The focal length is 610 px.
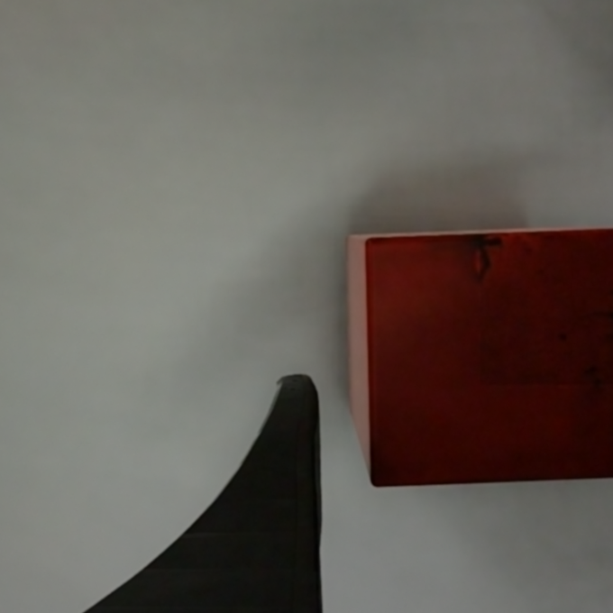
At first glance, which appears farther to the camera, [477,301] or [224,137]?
[224,137]

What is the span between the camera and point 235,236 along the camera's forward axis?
16.1 centimetres

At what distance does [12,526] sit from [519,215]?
164mm

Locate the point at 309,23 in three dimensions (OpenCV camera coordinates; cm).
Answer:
(0.1, -7.2, 15.4)

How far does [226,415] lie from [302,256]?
48 mm

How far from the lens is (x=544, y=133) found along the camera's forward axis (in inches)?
6.24

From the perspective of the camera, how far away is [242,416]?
16.7 centimetres

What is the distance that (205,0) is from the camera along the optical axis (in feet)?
0.50

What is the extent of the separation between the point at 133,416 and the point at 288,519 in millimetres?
105

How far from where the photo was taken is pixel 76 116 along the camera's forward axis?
156 mm

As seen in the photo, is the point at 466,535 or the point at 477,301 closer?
the point at 477,301

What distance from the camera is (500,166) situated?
6.27 inches

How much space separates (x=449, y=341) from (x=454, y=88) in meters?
0.08

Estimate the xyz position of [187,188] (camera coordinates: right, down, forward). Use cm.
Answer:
(-3.1, -3.1, 15.9)

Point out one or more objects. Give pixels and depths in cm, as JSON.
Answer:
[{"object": "red block", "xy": [440, 407], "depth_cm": 11.7}]

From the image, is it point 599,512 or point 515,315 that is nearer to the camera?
point 515,315

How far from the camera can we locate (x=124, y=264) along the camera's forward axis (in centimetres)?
16.1

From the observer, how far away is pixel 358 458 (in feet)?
0.55
